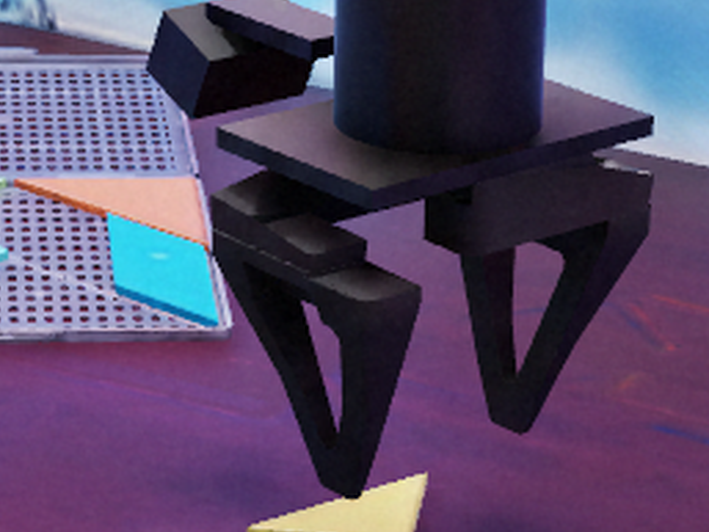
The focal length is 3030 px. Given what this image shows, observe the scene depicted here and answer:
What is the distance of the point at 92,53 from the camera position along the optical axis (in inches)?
51.96

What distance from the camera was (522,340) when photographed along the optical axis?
1047mm

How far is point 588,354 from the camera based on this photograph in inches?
40.85

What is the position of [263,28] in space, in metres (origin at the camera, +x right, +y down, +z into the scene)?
(-0.026, -0.067, 0.863)

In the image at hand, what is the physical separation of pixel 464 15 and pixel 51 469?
23.1 centimetres

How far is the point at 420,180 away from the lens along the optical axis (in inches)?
30.90

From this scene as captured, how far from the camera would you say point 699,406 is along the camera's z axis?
3.283 ft

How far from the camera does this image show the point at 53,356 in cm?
101.8

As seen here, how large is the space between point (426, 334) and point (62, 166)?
0.203 meters

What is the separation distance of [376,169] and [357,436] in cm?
7.8

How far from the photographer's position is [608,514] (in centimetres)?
92.4

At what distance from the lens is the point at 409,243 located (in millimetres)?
1127

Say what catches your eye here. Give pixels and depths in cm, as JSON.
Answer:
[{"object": "blue parallelogram", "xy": [166, 277], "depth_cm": 107.4}, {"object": "perforated tray", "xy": [73, 332], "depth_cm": 102.8}, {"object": "orange triangle", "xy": [183, 213], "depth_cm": 113.1}, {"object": "yellow triangle", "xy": [379, 514], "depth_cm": 91.0}]

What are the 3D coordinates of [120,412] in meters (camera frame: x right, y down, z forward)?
(-0.076, 0.047, 0.979)

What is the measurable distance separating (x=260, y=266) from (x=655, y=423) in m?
0.221
